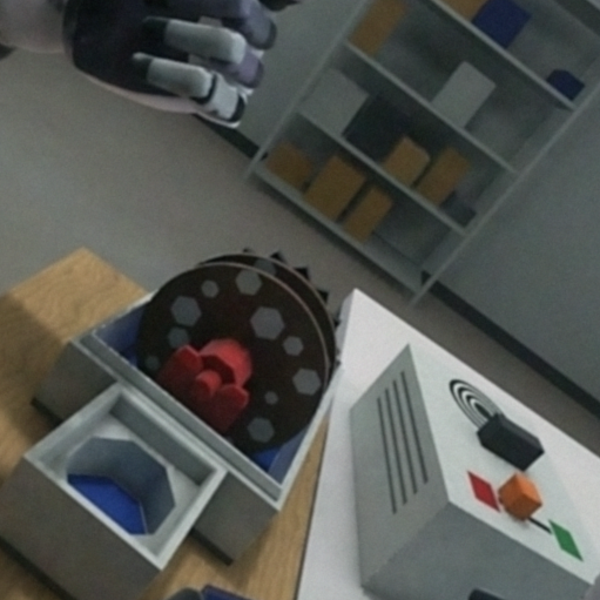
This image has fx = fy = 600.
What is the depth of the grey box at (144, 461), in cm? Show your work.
Actual size ≈ 13.0 cm
Edge pixels: (43, 415), (271, 520)
Apparent size = √((271 − 43)² + (520 − 415)²) = 251 px
Distance = focal length × actual size / apparent size = 600 × 13.0 / 251 = 31.1 cm
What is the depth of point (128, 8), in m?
0.29
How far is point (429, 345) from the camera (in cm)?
77.1
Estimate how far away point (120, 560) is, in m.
0.23
